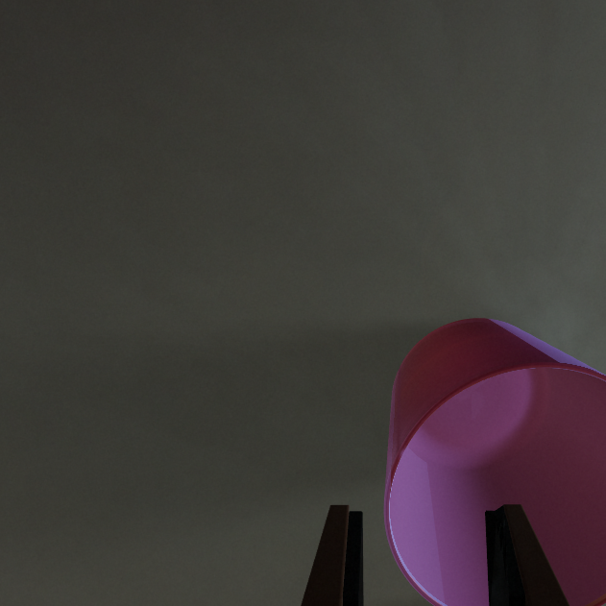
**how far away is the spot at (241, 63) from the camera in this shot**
283 millimeters

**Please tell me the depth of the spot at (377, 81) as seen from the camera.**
285 millimeters

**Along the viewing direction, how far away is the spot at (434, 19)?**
280 millimeters

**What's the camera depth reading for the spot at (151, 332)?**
303 millimeters

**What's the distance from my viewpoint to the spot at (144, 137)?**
288 millimeters

